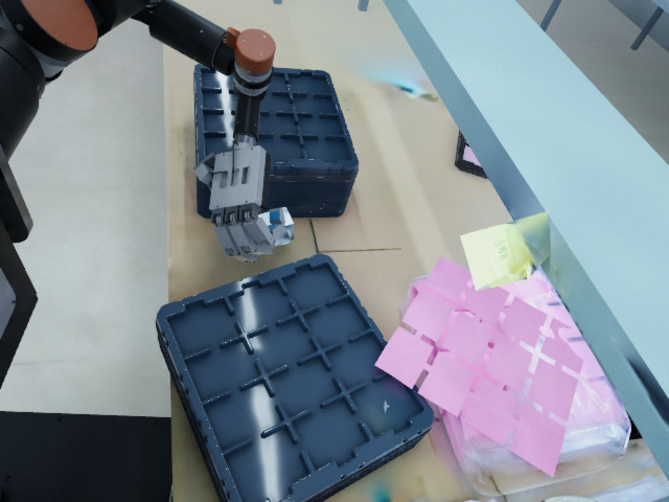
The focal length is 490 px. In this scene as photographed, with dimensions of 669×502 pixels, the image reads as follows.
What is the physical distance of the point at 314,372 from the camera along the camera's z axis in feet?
2.694

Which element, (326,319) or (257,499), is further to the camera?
(326,319)

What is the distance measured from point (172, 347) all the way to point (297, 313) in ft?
0.711

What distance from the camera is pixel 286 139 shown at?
1.101 meters

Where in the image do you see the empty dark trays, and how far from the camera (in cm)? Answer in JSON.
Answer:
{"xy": [333, 192], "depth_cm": 111.8}

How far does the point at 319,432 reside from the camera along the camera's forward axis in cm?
76.0

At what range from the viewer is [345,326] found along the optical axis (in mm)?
890

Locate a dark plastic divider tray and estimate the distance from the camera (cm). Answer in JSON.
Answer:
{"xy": [304, 367], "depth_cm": 82.4}

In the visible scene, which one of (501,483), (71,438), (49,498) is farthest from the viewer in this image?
(71,438)

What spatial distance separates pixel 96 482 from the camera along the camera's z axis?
109.2 centimetres

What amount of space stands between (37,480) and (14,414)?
17.3 cm

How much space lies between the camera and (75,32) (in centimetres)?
64.0

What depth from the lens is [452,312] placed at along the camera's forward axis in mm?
929

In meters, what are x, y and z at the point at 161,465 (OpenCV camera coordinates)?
(-0.403, 0.500, 1.138)

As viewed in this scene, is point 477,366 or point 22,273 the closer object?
point 22,273

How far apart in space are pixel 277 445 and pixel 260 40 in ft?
2.216

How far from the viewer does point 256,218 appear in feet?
2.823

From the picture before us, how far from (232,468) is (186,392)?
0.441ft

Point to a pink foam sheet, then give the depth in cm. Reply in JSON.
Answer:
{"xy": [483, 414], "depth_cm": 80.7}

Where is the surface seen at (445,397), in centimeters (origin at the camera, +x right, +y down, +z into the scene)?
(18.5, 24.4, 81.4)
